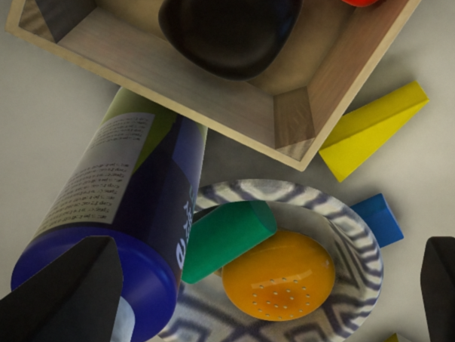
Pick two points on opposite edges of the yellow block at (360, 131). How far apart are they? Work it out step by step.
Real size ≈ 6.6 cm
Endpoints: (326, 163), (416, 81)
Apparent size = sqrt((416 - 326)^2 + (163 - 81)^2) = 122 px
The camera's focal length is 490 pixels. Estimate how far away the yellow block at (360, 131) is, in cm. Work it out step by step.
Distance = focal length * real size / apparent size = 490 * 6.6 / 122 = 26.5 cm
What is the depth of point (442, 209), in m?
0.316
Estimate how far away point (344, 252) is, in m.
0.310
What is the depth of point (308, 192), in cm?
26.0
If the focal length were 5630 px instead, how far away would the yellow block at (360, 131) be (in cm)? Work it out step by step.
Distance = focal length * real size / apparent size = 5630 * 6.6 / 122 = 304.6 cm
